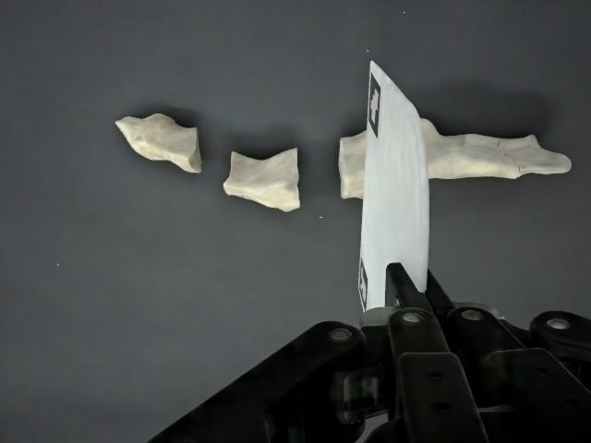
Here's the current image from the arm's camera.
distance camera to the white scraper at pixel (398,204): 16.3cm
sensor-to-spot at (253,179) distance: 25.8cm
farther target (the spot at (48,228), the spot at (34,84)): The spot at (48,228)
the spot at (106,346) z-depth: 34.3cm
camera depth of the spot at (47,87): 25.9cm
